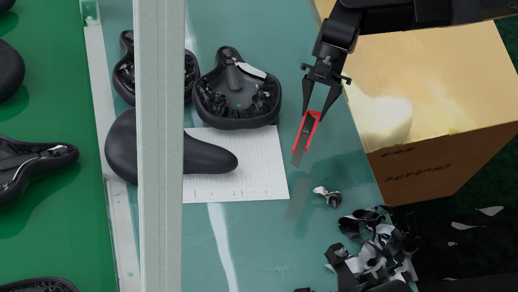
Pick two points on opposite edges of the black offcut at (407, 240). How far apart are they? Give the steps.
True span ≈ 6.2 cm
Edge pixels: (392, 230), (418, 248)
Span in pixels = √((418 - 392)² + (248 - 230)²) = 32 px
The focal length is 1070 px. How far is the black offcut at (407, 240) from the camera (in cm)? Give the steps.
Distance = focal length · true span / span in pixels = 1070 · 6.2 / 32 = 207.3 cm
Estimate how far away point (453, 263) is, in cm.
301.4
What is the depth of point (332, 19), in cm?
211.1
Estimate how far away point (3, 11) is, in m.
2.476
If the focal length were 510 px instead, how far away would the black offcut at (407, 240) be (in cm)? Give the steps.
Distance = focal length · true span / span in pixels = 510 · 6.2 / 32 = 98.8 cm
